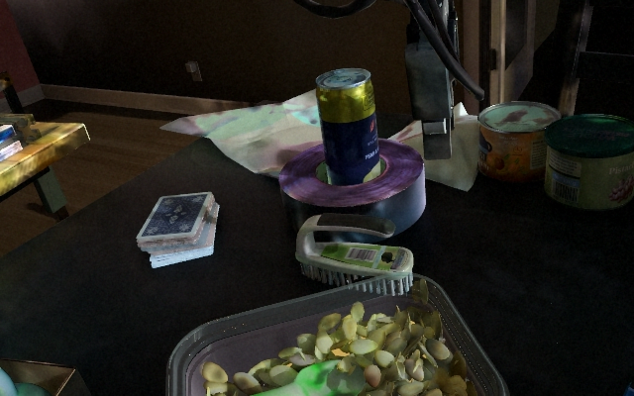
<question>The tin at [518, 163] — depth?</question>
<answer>58.7 cm.</answer>
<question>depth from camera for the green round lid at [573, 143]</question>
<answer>52.8 cm.</answer>
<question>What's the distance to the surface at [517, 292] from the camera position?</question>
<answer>45.4 cm.</answer>
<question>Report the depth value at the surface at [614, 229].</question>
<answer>50.8 cm.</answer>
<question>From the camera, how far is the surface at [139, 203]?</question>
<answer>68.3 cm.</answer>
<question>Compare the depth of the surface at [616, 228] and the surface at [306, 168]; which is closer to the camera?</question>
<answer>The surface at [616, 228].</answer>
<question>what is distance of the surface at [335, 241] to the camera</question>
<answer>54.2 cm.</answer>
